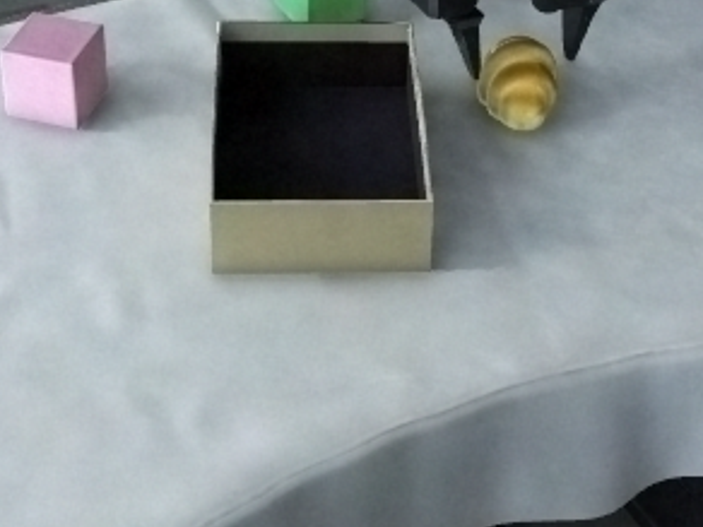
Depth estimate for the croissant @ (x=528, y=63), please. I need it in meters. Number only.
1.43
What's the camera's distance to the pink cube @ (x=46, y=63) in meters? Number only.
1.39
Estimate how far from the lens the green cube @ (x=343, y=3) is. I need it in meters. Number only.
1.54
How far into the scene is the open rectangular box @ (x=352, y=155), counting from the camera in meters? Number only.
1.41
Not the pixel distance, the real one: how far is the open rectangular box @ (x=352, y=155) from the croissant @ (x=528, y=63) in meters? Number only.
0.16
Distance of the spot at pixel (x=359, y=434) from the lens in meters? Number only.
1.18
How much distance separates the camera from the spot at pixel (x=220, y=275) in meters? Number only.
1.30
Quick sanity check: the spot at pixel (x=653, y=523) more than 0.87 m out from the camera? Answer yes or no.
Yes.
